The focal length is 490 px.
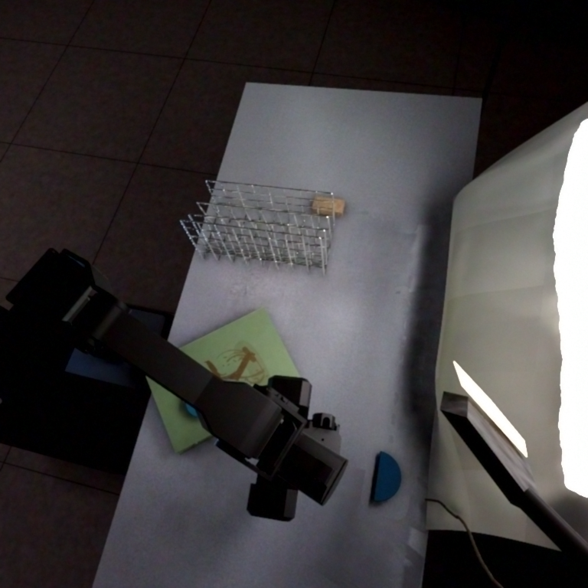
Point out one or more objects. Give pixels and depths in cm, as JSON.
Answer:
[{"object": "thin brownish cord", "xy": [491, 578], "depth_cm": 50.9}]

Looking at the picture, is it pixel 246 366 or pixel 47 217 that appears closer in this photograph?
pixel 246 366

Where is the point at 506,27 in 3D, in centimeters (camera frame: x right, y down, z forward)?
(53.0, -66.3, 122.5)

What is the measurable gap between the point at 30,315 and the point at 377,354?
0.541 meters

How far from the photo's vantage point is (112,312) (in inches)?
18.33

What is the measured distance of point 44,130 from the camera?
2134 millimetres

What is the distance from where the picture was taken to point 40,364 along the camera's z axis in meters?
1.367

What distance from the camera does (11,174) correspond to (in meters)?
2.047

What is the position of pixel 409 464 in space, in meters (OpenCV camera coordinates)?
(0.179, 0.265, 0.764)

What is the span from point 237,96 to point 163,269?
33.97 inches

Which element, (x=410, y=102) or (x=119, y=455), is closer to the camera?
(x=410, y=102)

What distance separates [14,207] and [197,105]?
2.820 feet

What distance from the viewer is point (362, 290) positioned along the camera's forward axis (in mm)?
890

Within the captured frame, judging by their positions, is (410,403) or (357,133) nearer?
(410,403)

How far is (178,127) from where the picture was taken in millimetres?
2078

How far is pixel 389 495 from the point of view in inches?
28.91

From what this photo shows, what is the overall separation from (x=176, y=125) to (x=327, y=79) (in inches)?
26.67

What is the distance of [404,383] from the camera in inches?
32.10
